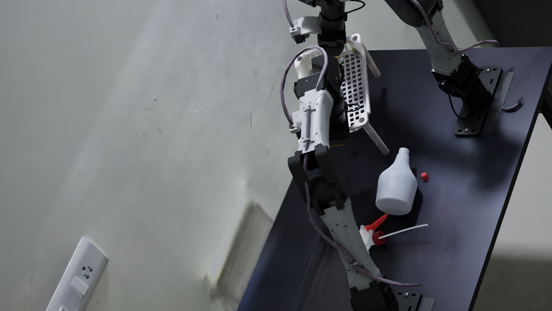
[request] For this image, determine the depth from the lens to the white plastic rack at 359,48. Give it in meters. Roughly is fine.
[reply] Roughly 3.4 metres from the viewpoint.
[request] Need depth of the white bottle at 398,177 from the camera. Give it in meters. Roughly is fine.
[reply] Approximately 3.2 metres.
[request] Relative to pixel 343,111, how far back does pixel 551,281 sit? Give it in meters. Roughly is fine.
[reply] Looks like 0.7 metres.
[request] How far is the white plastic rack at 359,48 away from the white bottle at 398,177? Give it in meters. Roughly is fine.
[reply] roughly 0.4 metres
